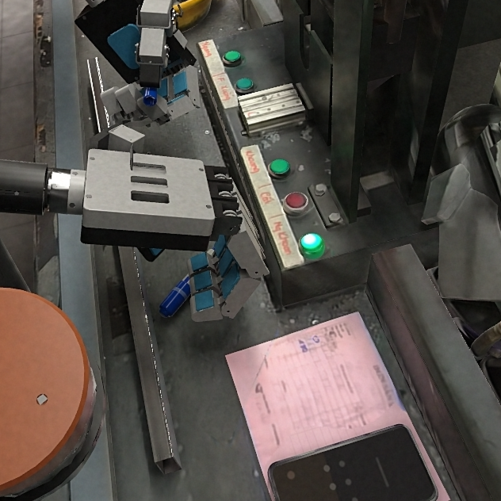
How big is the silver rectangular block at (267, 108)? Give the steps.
Actual span ≈ 8.1 cm
Edges: (242, 115), (301, 100)
Span in the image = √((301 - 242)² + (115 - 100)²) = 61 px
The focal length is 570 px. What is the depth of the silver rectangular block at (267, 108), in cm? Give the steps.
Depth = focal length · actual span / span in the image = 570 · 8.1 / 61 = 75.7 cm
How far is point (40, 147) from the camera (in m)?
0.908
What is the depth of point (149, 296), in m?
0.714
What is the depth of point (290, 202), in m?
0.664
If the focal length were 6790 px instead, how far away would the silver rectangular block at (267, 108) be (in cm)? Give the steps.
Depth = focal length · actual span / span in the image = 6790 · 8.1 / 61 = 901.6 cm
